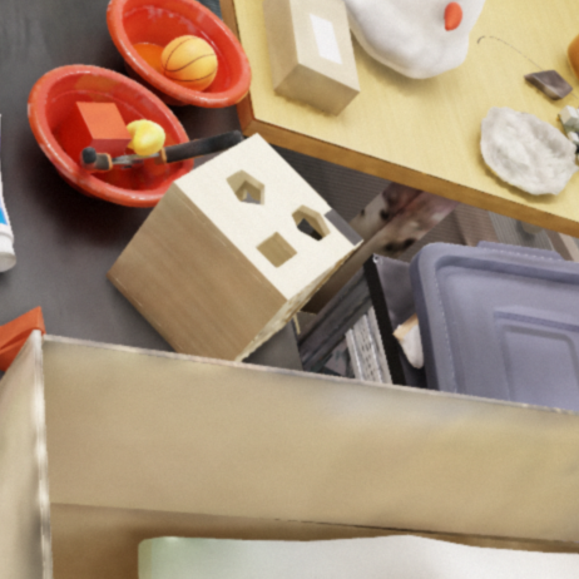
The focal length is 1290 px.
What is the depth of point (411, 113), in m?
1.589
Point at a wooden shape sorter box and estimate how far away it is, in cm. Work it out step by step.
Position in the image: (218, 278)
Endpoints: (154, 328), (303, 180)
Size in pixels = sqrt((303 - 154)^2 + (328 - 180)^2) = 210 px
True size: about 19.3 cm
Depth = focal length * true size / size in pixels = 1290 * 19.3 / 210 = 118.6 cm
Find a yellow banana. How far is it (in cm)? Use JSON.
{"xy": [153, 139], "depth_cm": 122.2}
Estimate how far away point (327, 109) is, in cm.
148.6
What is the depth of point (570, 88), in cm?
181.6
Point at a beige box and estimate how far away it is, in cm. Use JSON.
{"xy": [321, 65], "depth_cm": 146.3}
